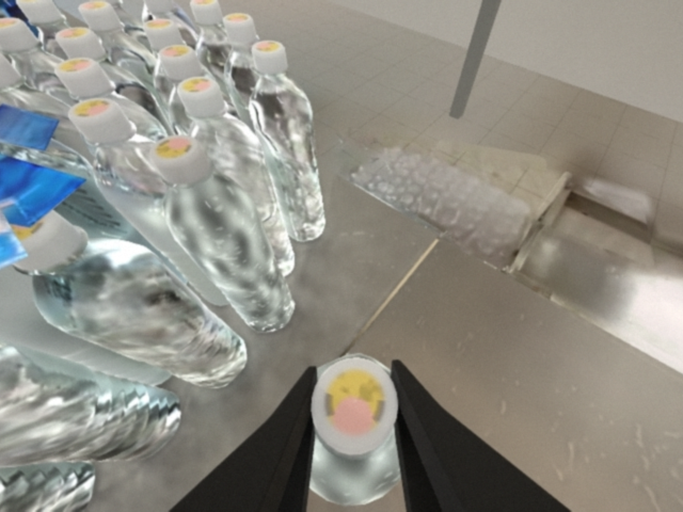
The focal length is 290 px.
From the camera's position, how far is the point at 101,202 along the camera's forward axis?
0.885 feet

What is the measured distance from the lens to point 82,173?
0.252 meters

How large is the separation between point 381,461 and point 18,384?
19.5 centimetres

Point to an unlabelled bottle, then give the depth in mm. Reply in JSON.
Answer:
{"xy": [97, 412], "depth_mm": 217}

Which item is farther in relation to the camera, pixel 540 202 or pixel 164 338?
pixel 540 202

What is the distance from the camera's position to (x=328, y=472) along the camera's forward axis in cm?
10.9

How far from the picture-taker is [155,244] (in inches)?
10.78

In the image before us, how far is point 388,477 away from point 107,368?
27.1cm

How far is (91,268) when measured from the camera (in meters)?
0.164

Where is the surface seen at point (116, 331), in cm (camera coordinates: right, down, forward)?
(-12.9, 4.4, 18.0)

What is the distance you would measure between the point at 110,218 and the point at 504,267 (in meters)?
1.160

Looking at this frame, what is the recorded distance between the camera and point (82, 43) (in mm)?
260

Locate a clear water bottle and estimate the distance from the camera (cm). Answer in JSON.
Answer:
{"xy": [220, 223], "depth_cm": 20.0}

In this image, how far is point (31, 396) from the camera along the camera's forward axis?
0.174m

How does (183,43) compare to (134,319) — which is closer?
(134,319)

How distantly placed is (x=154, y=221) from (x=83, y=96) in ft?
0.341

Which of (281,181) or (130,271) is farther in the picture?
(281,181)

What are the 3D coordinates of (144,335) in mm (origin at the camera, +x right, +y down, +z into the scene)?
(-124, 51, 196)

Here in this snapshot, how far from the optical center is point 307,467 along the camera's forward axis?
8.9 centimetres
